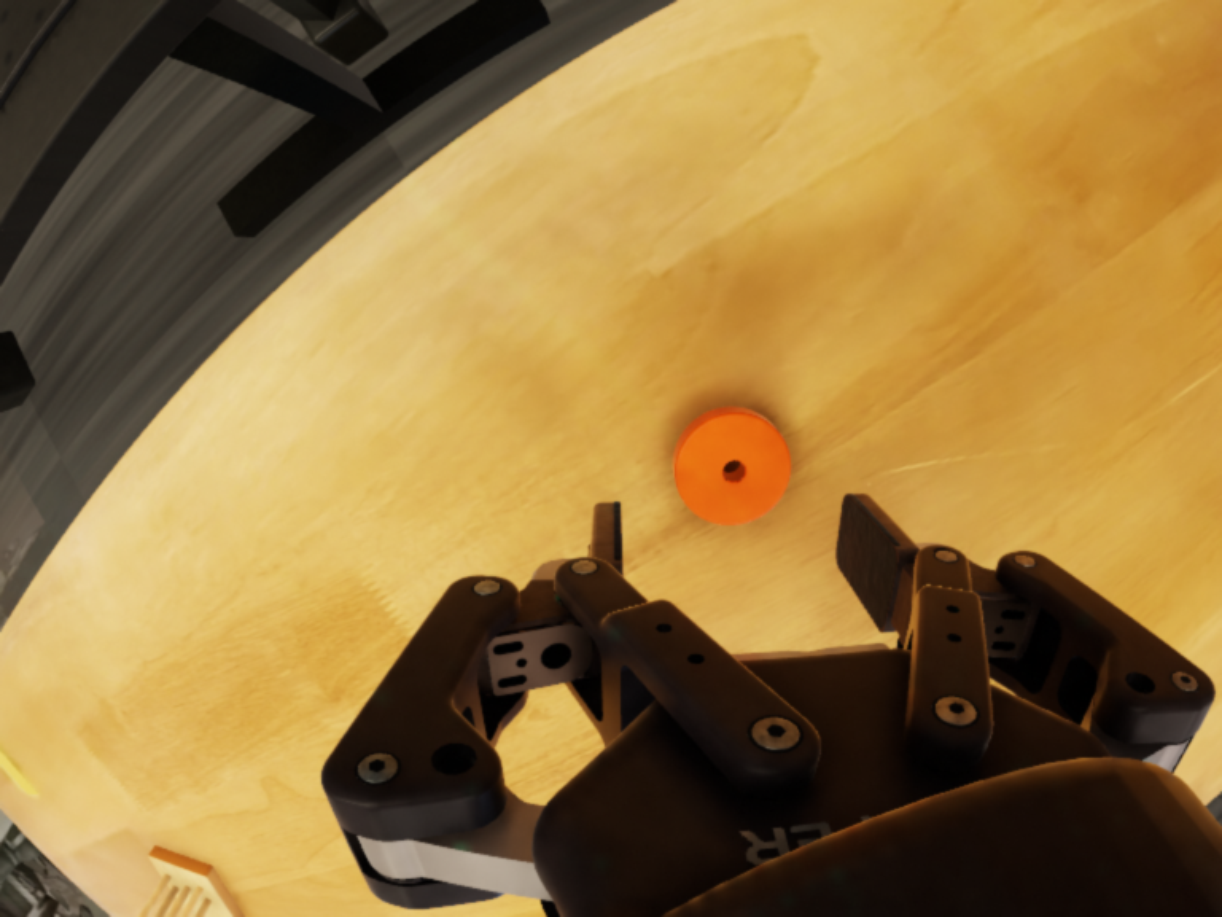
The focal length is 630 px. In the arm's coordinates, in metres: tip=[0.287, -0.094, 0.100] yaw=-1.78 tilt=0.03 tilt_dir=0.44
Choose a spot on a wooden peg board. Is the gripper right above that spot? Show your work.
Wooden peg board: pixel (179, 874)
Where the gripper would land: (719, 495)
Error right in the image: about -0.319 m
Error up in the image: about -0.270 m
Image right, in the arm's axes = (cos(yaw), sin(yaw)) = (cos(-1.78), sin(-1.78)) = (-0.208, -0.978)
Image up, in the arm's axes = (-sin(yaw), cos(yaw)) = (0.978, -0.208)
Move = error right * image right + error up * image up = -0.319 * (-0.208, -0.978) + (-0.270) * (0.978, -0.208) = (-0.198, 0.368) m
New position = tip + move = (0.287, -0.094) + (-0.198, 0.368) = (0.089, 0.274) m
Length of the move = sqrt((-0.198)^2 + 0.368^2) = 0.418 m
Lined up (within 0.02 m)? 0.418 >= 0.02, so no
